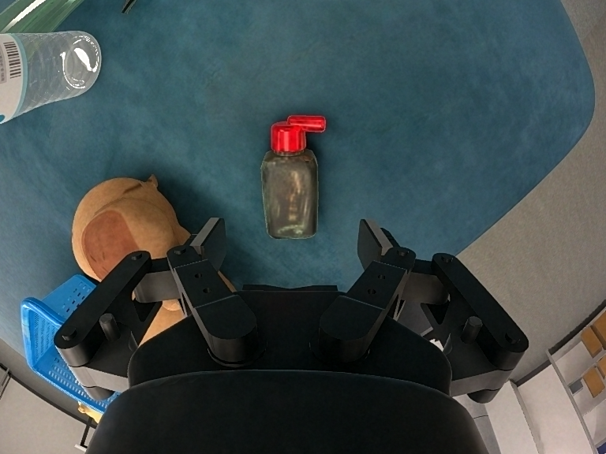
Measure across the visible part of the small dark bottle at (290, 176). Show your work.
Physical size ≈ 4.5 cm
Edges: (261, 174), (317, 178)
Size in the image = √((317 - 261)² + (178 - 174)²) = 56 px
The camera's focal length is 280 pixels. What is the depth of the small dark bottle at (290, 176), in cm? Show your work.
Distance from the camera = focal length · physical size / size in the image = 280 · 4.5 / 56 = 22.5 cm
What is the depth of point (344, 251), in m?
0.299
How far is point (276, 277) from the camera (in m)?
0.317
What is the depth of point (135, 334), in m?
0.084
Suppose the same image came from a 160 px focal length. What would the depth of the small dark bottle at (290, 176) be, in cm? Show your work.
Distance from the camera = focal length · physical size / size in the image = 160 · 4.5 / 56 = 12.9 cm
